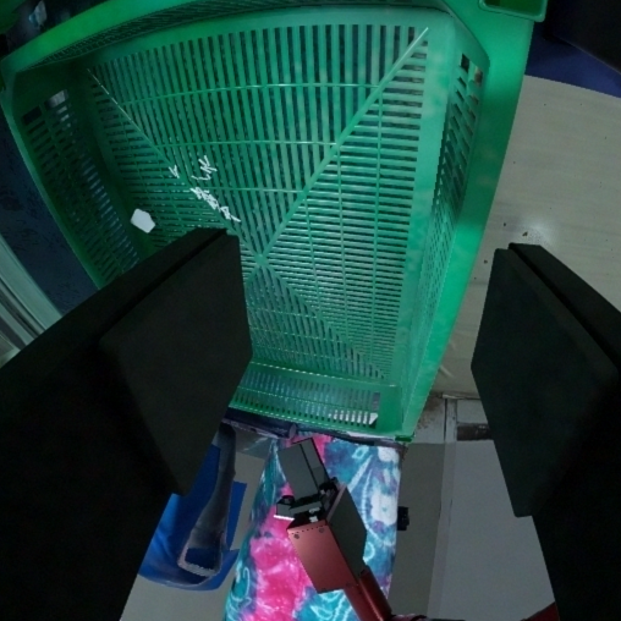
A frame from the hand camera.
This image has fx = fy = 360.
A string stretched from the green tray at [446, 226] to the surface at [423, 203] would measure 4.4 centimeters.
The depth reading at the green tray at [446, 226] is 16.1 centimeters.
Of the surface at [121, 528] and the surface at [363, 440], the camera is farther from the surface at [363, 440].
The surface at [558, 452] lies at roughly 3.0 centimeters from the camera.
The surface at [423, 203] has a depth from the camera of 19.8 centimeters.
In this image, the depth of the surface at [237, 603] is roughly 43.6 centimeters.
